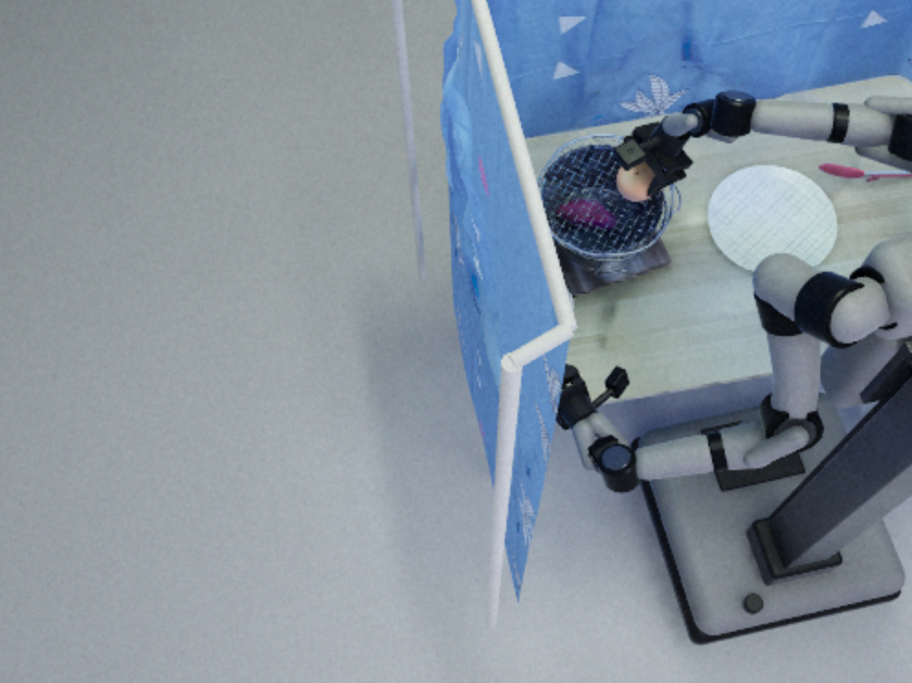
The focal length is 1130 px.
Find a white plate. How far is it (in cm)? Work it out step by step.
Position in the image: (740, 217)
Endpoints: (708, 218), (836, 218)
Span in pixels = 836 - 708 = 128 px
Actual span ~ 25.0 cm
Depth = focal length * actual span / span in pixels = 1130 * 25.0 / 128 = 220.7 cm
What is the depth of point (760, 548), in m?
2.436
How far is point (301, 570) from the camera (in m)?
2.761
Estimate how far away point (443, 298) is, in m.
3.061
